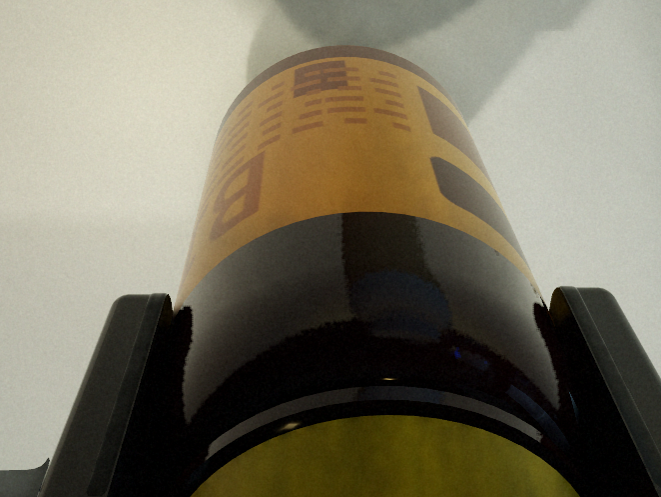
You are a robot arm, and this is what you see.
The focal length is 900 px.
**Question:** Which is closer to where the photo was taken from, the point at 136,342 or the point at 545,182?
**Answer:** point at 136,342

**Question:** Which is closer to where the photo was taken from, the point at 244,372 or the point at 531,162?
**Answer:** point at 244,372

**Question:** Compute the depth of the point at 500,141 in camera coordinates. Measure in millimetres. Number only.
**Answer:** 191

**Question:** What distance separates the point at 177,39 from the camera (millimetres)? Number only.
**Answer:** 179

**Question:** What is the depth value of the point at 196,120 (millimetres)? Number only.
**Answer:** 187

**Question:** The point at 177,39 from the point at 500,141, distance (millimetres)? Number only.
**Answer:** 70

